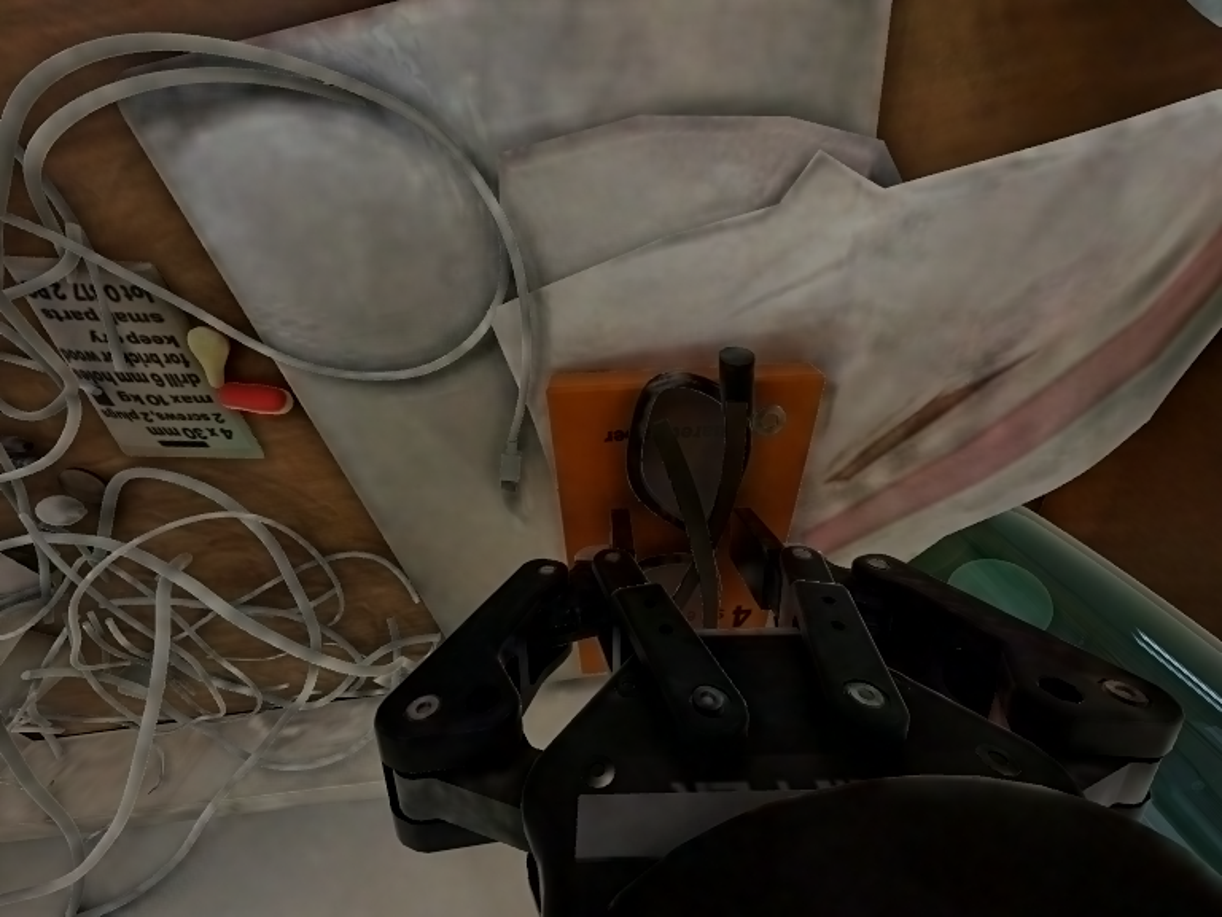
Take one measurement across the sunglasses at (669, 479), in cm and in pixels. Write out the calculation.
True size ≈ 3.8 cm
Edges: (627, 472), (738, 491)
Apparent size = sqrt((738 - 627)^2 + (491 - 472)^2) = 113 px
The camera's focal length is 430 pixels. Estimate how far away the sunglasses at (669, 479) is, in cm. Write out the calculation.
Depth = focal length * true size / apparent size = 430 * 3.8 / 113 = 14.5 cm
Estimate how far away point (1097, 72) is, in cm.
13.2
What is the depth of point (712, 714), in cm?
6.5
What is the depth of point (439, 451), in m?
0.179
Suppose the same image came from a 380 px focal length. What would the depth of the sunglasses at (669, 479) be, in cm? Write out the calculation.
Depth = focal length * true size / apparent size = 380 * 3.8 / 113 = 12.8 cm
